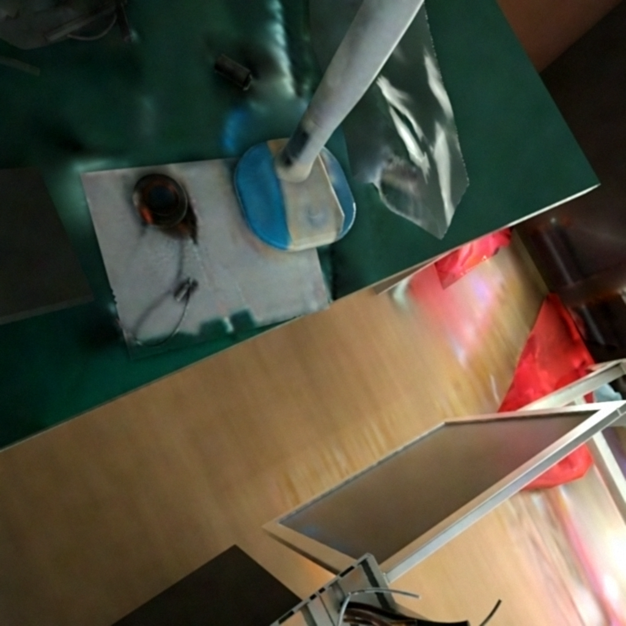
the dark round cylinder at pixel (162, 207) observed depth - 21.8 inches
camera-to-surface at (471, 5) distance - 33.7 inches
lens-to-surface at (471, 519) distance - 27.8 inches
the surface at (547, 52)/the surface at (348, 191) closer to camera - the surface at (348, 191)
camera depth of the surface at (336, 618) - 20.9 inches
